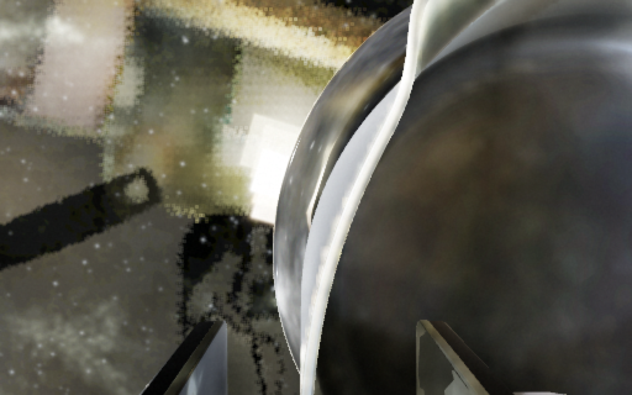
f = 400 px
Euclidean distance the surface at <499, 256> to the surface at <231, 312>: 11 centimetres
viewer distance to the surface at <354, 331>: 15 centimetres
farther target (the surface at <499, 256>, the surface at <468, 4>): the surface at <499, 256>
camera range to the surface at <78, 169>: 17 centimetres
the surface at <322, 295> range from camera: 6 centimetres
